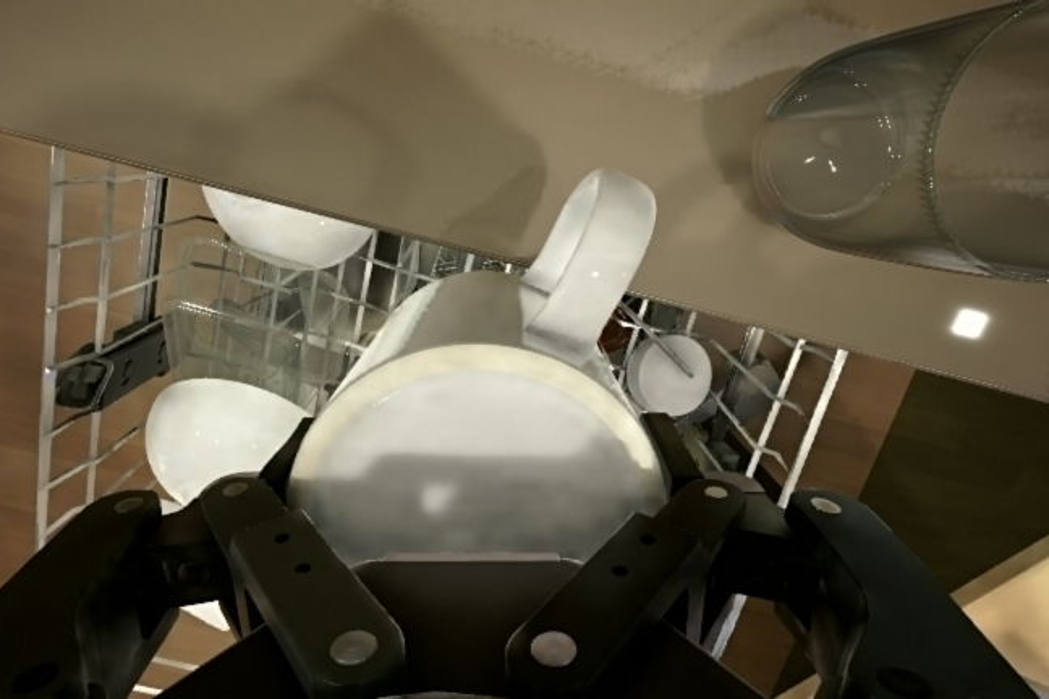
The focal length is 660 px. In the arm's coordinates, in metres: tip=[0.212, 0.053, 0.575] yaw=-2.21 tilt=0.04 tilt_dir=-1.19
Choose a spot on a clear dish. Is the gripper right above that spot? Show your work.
Clear dish: pixel (230, 317)
Going straight down, the gripper lands at: (489, 233)
Offset right in the picture ~ -0.187 m
Offset up in the picture ~ -0.033 m
Picture right, in the arm's axes = (cos(yaw), sin(yaw)) = (cos(-2.21), sin(-2.21)) = (-0.597, -0.803)
Picture up, in the arm's axes = (-sin(yaw), cos(yaw)) = (0.803, -0.597)
Move = offset right * picture right + offset up * picture up = -0.187 * (-0.597, -0.803) + (-0.033) * (0.803, -0.597) = (0.085, 0.170) m
Target = tip + move = (0.212, 0.053) + (0.085, 0.170) = (0.297, 0.223) m
Distance to move = sqrt(0.085**2 + 0.170**2) = 0.190 m
Lined up (within 0.02 m)? 0.190 >= 0.02, so no
